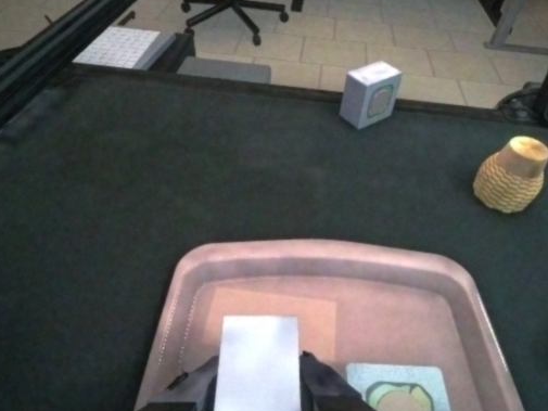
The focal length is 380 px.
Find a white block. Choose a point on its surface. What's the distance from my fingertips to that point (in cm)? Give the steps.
Where the fingertips would meet: at (262, 383), depth: about 11.5 cm
White block: at (251, 346), depth: about 10.2 cm
Ahead = object depth - fingertip depth = 10.2 - 11.5 = -1.3 cm
Right of the fingertips: about -0.2 cm
Down from the fingertips: about -1.6 cm
Total distance = sqrt(ahead^2 + right^2 + down^2) = sqrt((-1.3)^2 + (-0.2)^2 + (-1.6)^2) = 2.1 cm
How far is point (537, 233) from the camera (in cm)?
22.9
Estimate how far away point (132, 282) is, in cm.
19.1
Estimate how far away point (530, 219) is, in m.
0.236
